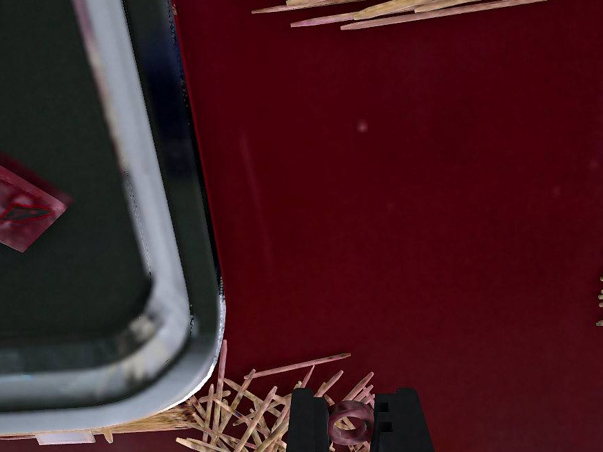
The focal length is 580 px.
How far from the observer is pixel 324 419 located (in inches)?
3.80

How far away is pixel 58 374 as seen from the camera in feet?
0.493

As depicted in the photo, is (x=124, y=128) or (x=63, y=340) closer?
(x=124, y=128)

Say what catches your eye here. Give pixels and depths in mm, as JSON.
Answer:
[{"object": "small ring", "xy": [366, 434], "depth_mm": 104}]

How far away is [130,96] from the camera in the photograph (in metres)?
0.110

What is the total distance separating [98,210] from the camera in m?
0.133

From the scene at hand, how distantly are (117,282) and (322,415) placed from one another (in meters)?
0.070

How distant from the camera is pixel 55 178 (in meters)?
0.129

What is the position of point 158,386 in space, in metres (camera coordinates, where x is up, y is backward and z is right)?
(-0.039, -0.142, -0.035)

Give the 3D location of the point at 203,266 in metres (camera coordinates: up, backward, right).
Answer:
(-0.009, -0.123, -0.021)

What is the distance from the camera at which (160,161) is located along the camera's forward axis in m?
0.111

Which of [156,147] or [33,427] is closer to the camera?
[156,147]

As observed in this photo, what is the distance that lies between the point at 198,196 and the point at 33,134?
40mm

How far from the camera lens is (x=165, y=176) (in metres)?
0.112

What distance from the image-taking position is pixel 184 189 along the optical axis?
0.372ft

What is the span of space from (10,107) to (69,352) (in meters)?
0.066

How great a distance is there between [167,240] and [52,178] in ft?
0.096
